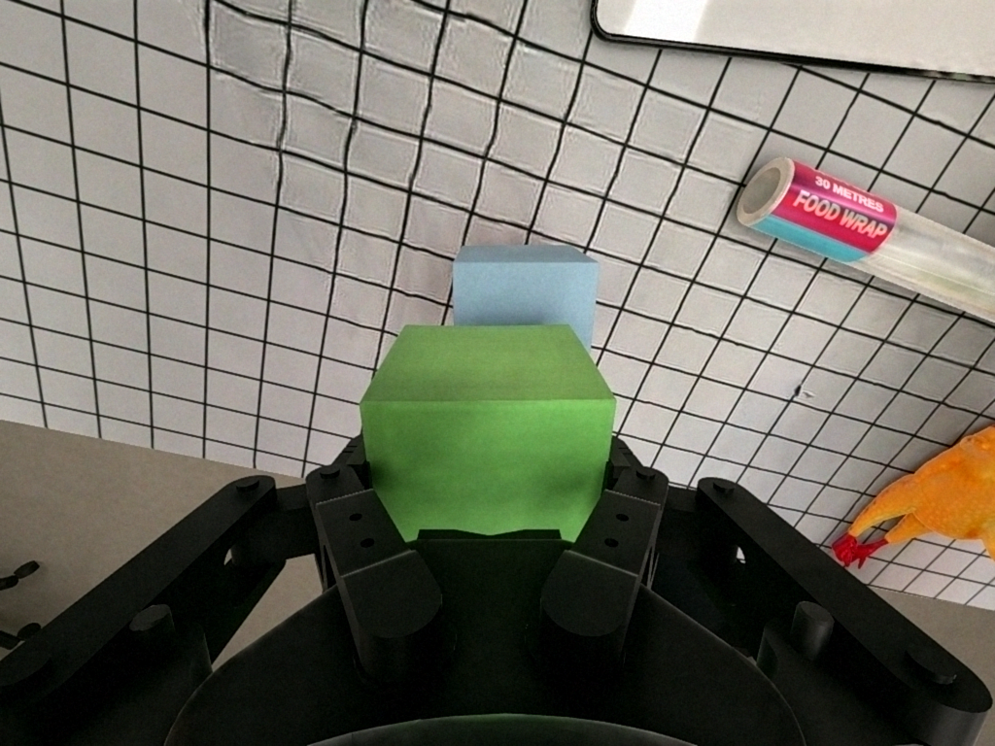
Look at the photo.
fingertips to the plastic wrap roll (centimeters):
25.8 to the right, 9.5 up, 14.3 forward
